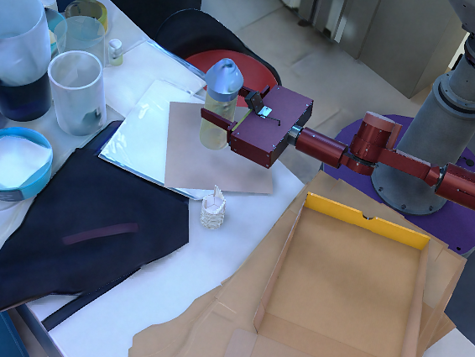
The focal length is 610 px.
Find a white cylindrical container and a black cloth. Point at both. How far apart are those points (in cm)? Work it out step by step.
White cylindrical container: at (81, 72), depth: about 123.3 cm
Black cloth: at (65, 249), depth: about 106.3 cm
Gap across the image: about 33.2 cm
Depth gap = 123.3 - 106.3 = 17.0 cm
Distance = sqrt(gap across the image^2 + depth gap^2) = sqrt(33.2^2 + 17.0^2) = 37.3 cm
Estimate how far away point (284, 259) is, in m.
1.117
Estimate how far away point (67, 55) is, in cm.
118.6
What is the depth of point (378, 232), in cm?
117.0
